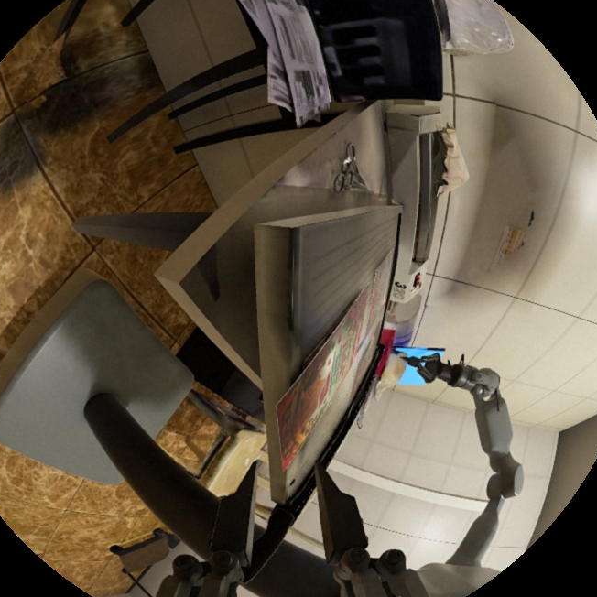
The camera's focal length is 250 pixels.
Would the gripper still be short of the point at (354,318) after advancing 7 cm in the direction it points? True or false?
true
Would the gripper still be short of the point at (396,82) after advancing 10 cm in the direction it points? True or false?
true
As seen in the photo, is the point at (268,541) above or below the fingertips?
below
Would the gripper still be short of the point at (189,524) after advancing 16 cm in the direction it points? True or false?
false
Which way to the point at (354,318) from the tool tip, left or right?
right
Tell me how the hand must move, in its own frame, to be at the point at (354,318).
right by 6.5 cm, up by 5.4 cm, forward by 11.3 cm
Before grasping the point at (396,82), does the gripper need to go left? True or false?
false
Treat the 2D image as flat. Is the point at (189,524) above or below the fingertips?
below
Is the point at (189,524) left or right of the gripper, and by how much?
left by 15.9 cm
